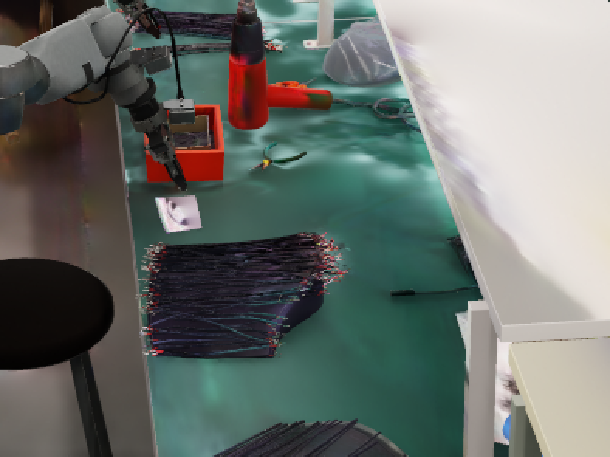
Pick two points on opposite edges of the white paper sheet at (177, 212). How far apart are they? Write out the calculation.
Physical size ≈ 6.6 cm
Edges: (159, 216), (198, 209)
Apparent size = sqrt((198 - 159)^2 + (216 - 209)^2) = 40 px
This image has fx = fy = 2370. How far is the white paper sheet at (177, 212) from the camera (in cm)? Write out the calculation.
Distance = focal length * physical size / apparent size = 2370 * 6.6 / 40 = 391.1 cm
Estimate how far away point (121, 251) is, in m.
5.27
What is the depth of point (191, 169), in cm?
395.5
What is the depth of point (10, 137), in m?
5.54
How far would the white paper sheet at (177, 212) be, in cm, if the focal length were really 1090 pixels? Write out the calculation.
Distance = focal length * physical size / apparent size = 1090 * 6.6 / 40 = 179.8 cm
